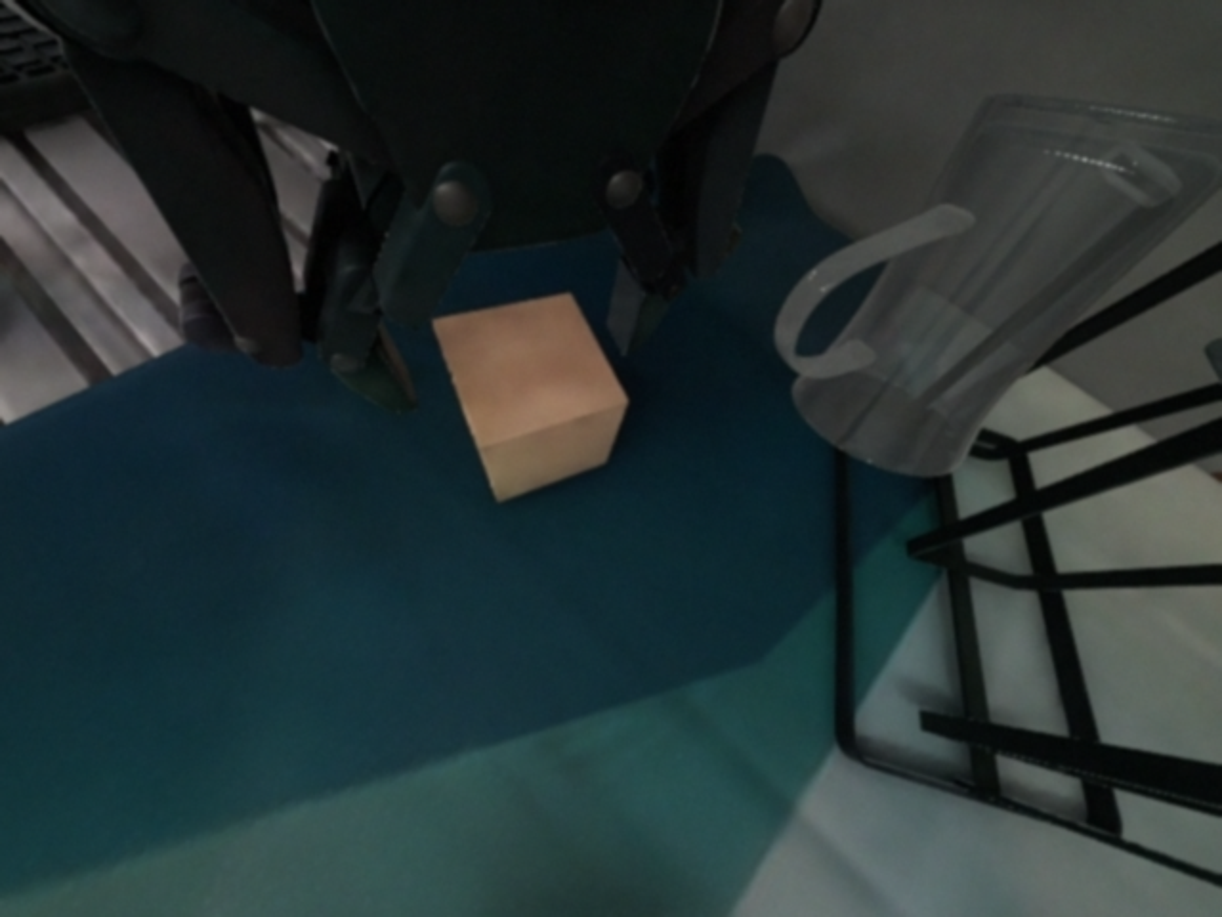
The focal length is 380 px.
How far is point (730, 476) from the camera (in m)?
0.21
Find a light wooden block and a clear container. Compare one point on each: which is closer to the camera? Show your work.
Light wooden block: pixel (510, 363), depth ≈ 14.6 cm
Clear container: pixel (1020, 253), depth ≈ 12.3 cm
Compare the depths: 12.3 < 14.6
Closer to the camera: clear container
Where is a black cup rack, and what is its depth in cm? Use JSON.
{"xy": [1205, 778], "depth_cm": 8.1}
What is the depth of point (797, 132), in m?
0.33
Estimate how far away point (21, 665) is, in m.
0.13
